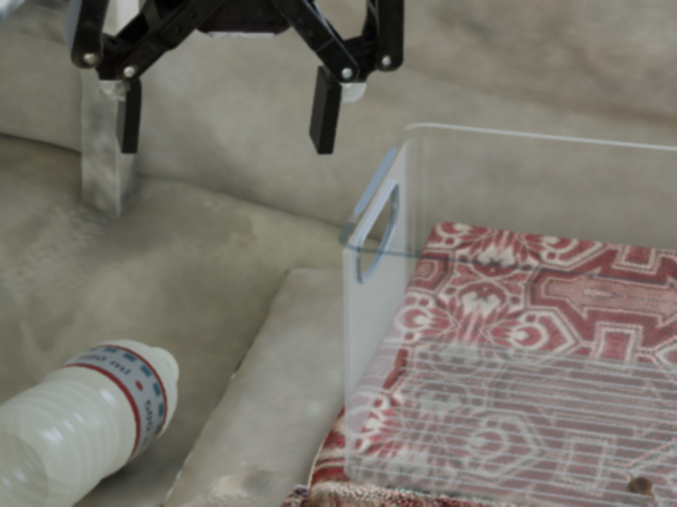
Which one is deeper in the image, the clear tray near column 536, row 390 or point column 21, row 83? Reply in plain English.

It would be point column 21, row 83.

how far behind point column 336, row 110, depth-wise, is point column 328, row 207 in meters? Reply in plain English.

Around 0.4m, I think.

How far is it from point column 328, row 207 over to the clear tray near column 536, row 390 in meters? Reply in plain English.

I'd say 0.4m.

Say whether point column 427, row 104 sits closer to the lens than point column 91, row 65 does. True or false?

False.

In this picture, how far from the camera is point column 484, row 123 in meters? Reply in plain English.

Somewhere near 1.2m.

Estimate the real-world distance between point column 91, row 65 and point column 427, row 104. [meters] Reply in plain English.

~0.4m

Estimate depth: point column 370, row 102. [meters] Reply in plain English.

It's about 1.3m away.

